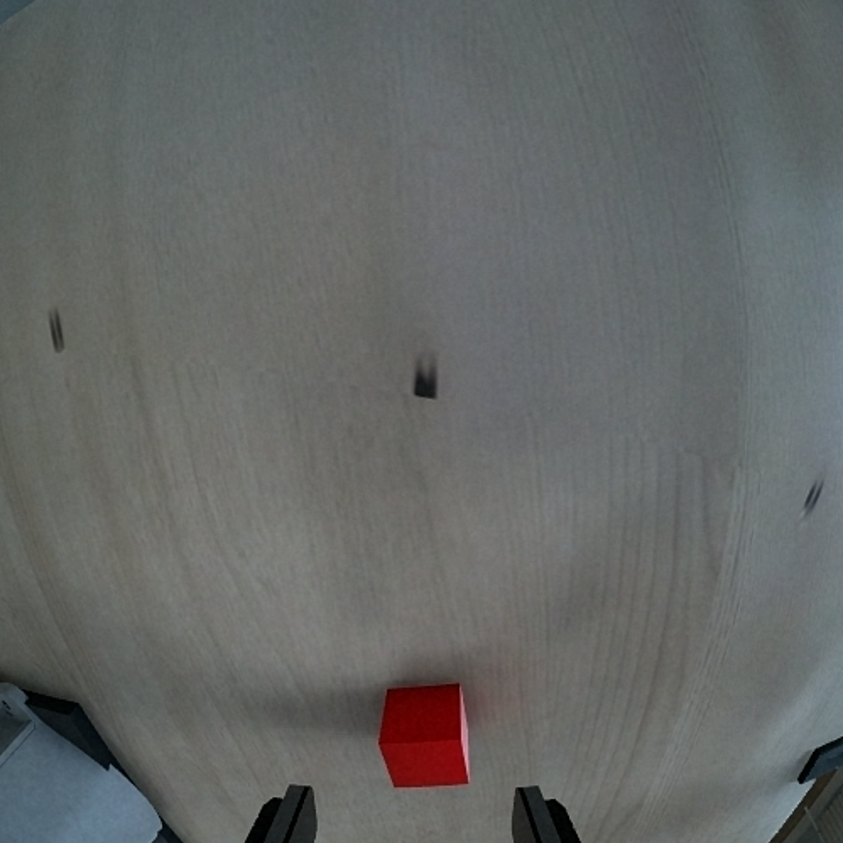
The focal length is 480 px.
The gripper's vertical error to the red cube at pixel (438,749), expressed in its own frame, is 0.9 centimeters up.
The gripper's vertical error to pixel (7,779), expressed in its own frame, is 6.6 centimeters down.
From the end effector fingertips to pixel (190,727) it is 14.0 centimeters.
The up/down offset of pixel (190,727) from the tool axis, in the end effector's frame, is 2.1 centimeters down.
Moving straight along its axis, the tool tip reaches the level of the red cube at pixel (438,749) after 2.6 centimeters.
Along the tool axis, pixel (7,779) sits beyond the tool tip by 3.2 centimeters.
